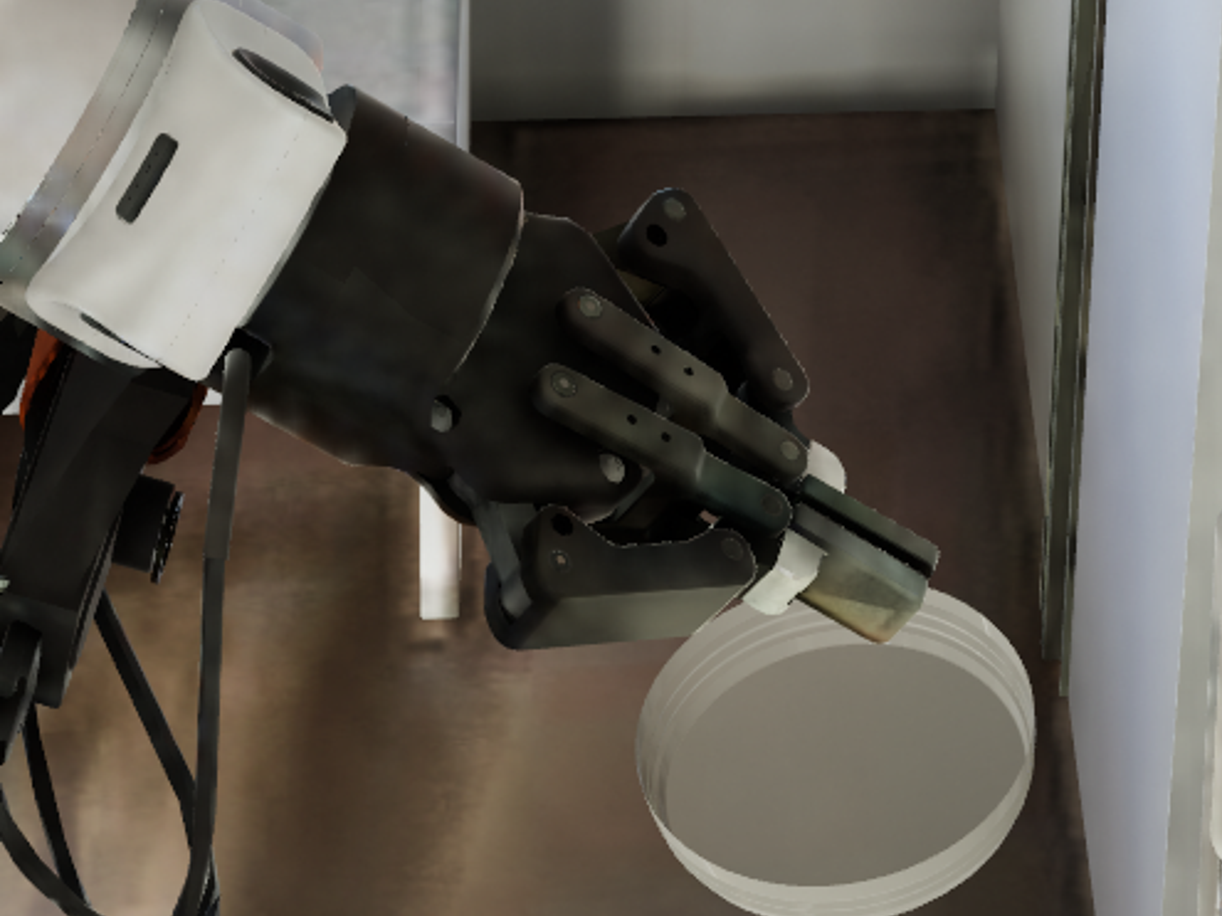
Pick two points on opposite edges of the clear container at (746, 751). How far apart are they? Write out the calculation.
Actual span ≈ 9.0 cm
Edges: (639, 776), (1034, 745)
Span in the image = sqrt((1034 - 639)^2 + (776 - 745)^2) = 396 px
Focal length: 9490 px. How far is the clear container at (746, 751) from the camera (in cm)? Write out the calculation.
Distance from the camera = focal length * actual span / span in the image = 9490 * 9.0 / 396 = 215.7 cm
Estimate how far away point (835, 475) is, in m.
2.181
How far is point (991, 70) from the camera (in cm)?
395.7
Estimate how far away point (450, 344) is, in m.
2.112
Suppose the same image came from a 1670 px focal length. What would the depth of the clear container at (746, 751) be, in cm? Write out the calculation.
Distance from the camera = focal length * actual span / span in the image = 1670 * 9.0 / 396 = 38.0 cm
